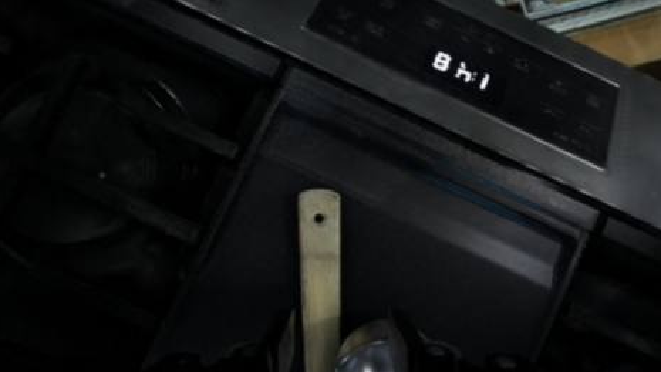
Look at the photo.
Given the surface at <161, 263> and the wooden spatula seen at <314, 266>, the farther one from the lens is the surface at <161, 263>.
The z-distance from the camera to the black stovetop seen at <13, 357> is 20.0 cm.
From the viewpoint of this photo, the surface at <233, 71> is 22.9 cm away.
